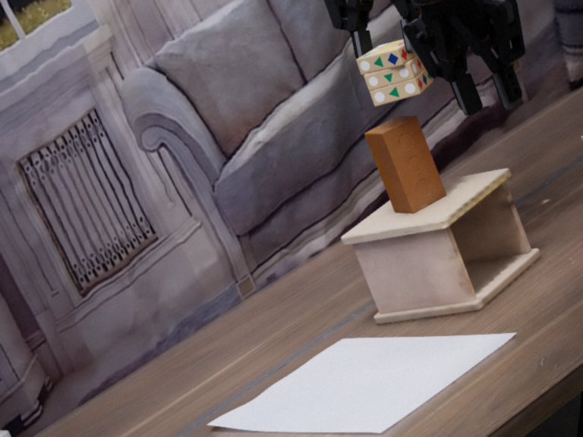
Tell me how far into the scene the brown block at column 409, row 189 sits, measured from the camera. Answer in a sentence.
From where the picture was taken, the brown block at column 409, row 189 is about 2.36 m away.

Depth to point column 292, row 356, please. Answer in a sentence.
From where the picture was taken, point column 292, row 356 is about 2.42 m away.

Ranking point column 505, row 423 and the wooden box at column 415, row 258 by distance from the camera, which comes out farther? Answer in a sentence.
Between the wooden box at column 415, row 258 and point column 505, row 423, the one that lies farther from the camera is the wooden box at column 415, row 258.

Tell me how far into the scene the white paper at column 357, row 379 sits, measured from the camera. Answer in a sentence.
From where the picture was taken, the white paper at column 357, row 379 is about 2.25 m away.

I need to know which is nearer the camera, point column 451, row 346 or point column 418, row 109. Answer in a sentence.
Checking point column 451, row 346 against point column 418, row 109, the one with less depth is point column 451, row 346.

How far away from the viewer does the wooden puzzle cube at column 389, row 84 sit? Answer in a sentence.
The estimated depth of the wooden puzzle cube at column 389, row 84 from the camera is 2.33 m.

